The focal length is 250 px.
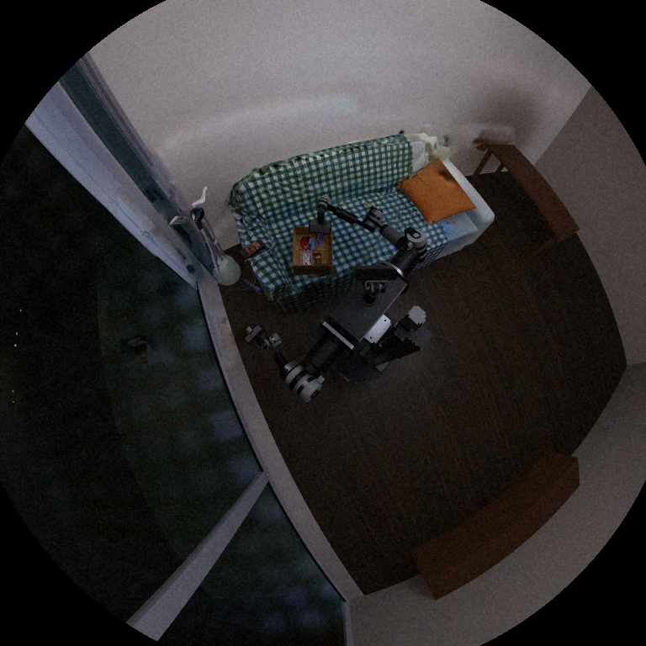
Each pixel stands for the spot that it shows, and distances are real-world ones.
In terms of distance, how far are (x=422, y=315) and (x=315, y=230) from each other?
3.321 feet

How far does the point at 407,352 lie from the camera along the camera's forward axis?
103.5 centimetres

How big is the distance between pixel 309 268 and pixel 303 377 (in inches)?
33.10

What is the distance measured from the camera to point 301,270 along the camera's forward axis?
162.3cm

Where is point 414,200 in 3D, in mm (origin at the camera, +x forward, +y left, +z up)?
(1769, -749, 1005)

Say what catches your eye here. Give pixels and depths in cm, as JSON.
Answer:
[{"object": "orange cushion", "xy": [445, 201], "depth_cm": 164.2}, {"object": "brown cardboard box", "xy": [328, 251], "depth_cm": 170.8}]

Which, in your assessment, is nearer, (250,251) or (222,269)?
(250,251)

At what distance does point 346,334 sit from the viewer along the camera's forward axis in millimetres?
1021

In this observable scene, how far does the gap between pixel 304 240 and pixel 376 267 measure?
999 mm

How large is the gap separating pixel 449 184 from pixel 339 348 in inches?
66.47

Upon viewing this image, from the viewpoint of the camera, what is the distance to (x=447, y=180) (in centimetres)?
163.3

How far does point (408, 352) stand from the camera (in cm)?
102.7

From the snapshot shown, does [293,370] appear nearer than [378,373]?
Yes

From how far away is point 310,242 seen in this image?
1.72 meters

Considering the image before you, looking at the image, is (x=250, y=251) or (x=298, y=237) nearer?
(x=250, y=251)

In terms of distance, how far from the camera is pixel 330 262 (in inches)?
66.29

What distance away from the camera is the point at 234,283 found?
2.09 meters

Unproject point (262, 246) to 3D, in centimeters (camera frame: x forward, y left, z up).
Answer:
(157.5, 40.4, 51.7)
